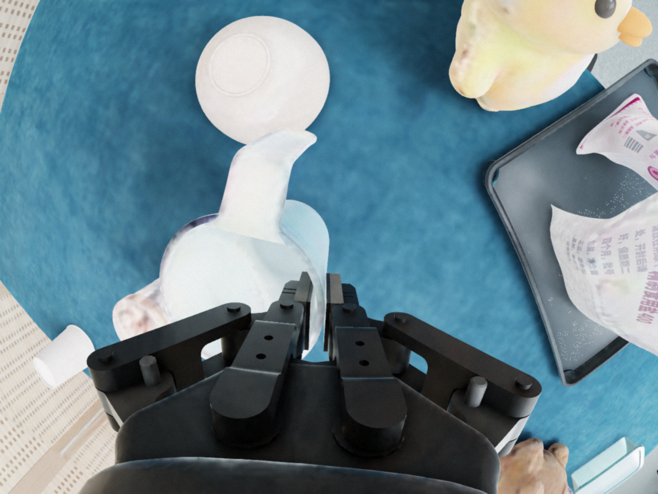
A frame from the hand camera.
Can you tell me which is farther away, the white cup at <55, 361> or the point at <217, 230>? The white cup at <55, 361>.
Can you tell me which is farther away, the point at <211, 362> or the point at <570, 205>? The point at <570, 205>.
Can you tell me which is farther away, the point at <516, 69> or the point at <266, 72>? The point at <266, 72>.
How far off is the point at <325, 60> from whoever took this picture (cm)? About 23.8 cm from the camera.
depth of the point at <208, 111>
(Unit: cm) Looks like 22.2 cm.
